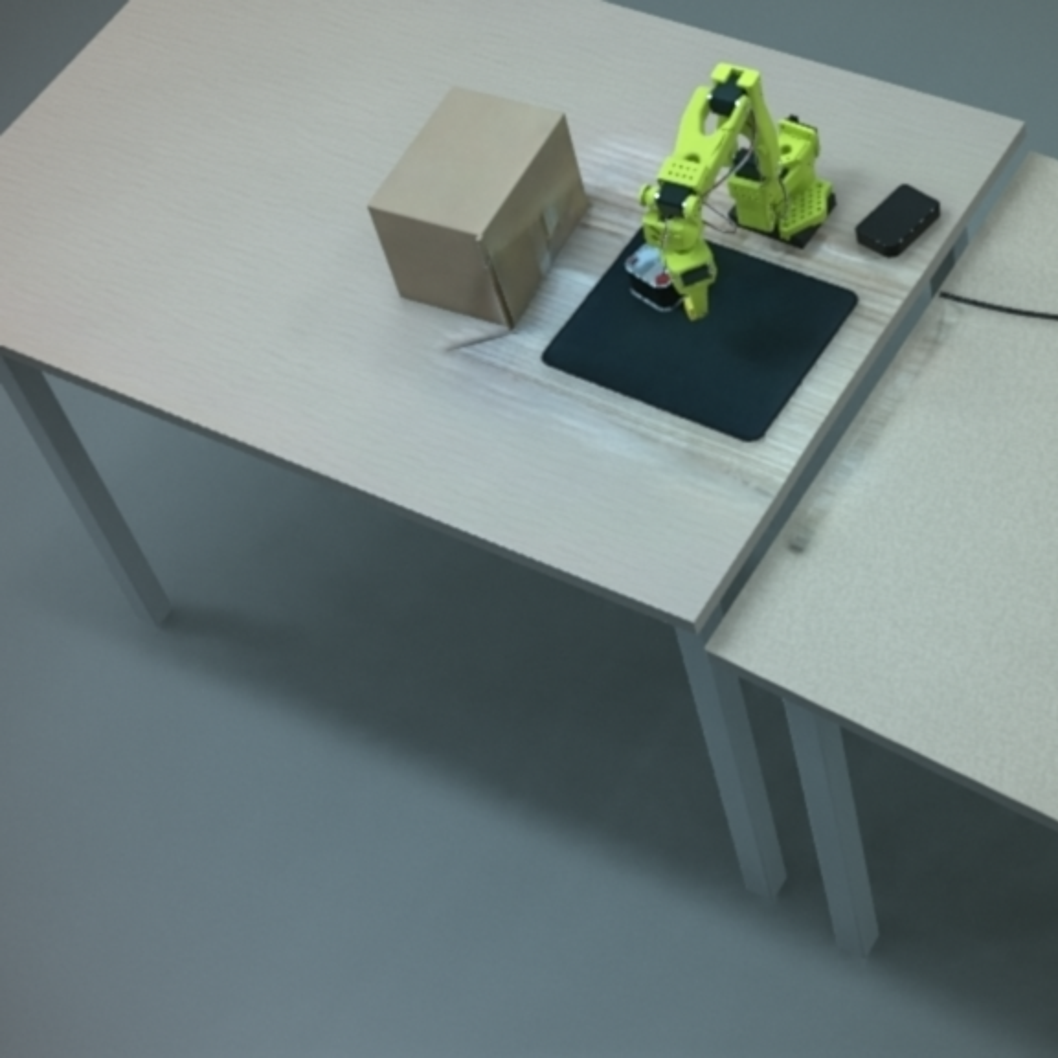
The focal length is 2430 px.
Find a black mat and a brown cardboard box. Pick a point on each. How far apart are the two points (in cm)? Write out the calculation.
Black mat: pixel (755, 329), depth ≈ 271.6 cm
Brown cardboard box: pixel (474, 243), depth ≈ 266.9 cm
Gap across the image ≈ 32.2 cm
Depth gap = 271.6 − 266.9 = 4.7 cm
Distance = √(gap across the image² + depth gap²) = √(32.2² + 4.7²) = 32.5 cm
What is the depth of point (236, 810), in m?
3.33
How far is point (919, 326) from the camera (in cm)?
274.9
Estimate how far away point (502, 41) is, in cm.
307.3
